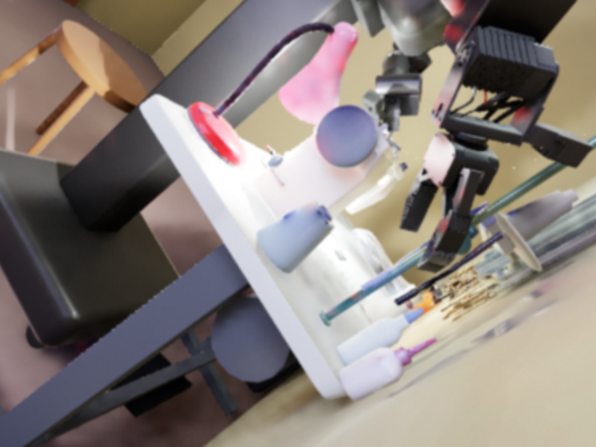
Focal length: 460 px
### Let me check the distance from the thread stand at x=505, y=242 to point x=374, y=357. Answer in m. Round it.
0.26 m

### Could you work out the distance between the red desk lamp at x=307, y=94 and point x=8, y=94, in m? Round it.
1.51 m

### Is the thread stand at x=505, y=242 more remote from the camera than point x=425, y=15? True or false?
False

